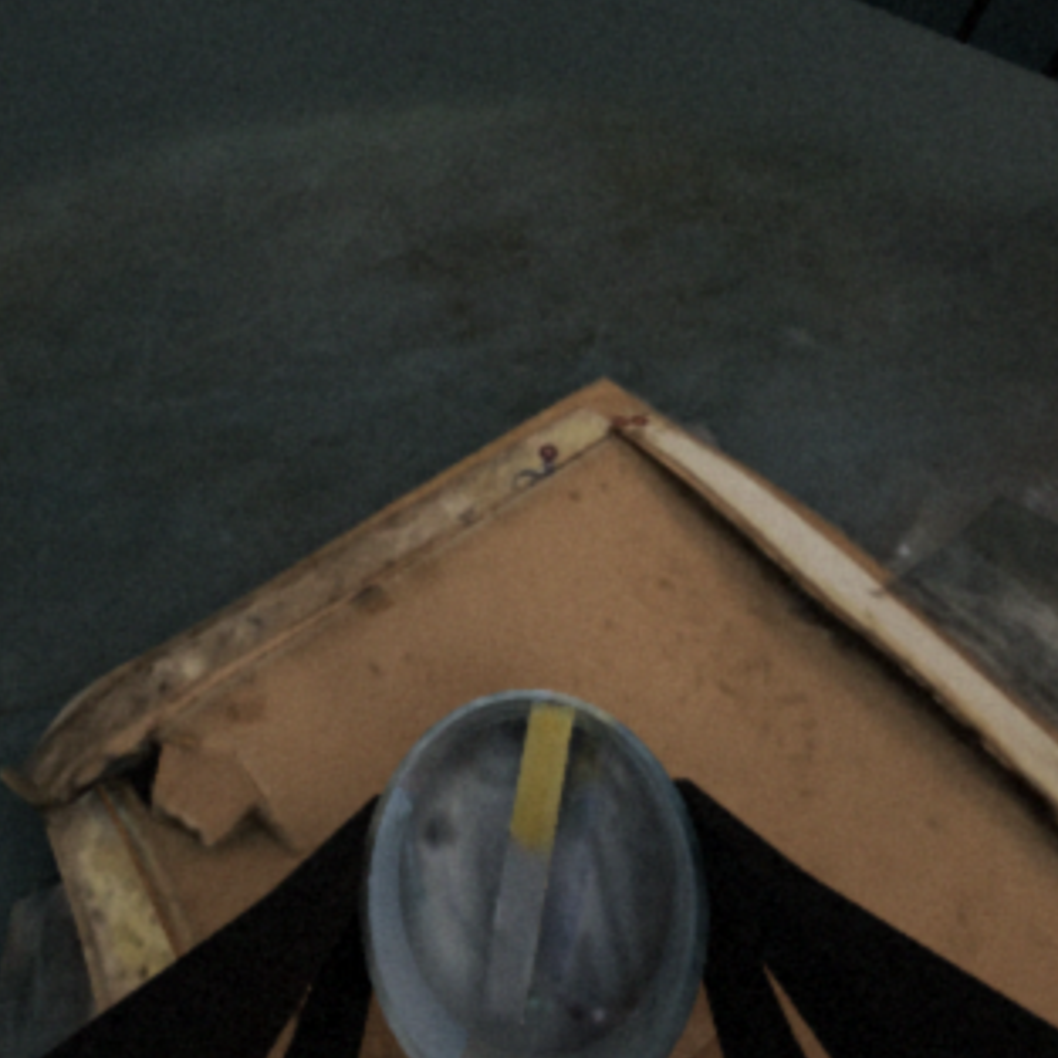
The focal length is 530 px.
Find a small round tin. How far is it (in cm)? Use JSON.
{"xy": [589, 1032], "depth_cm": 8.4}
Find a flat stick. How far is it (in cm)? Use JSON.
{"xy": [535, 789], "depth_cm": 9.1}
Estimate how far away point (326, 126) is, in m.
0.380
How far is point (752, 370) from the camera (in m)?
0.234
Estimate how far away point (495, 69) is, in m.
0.420
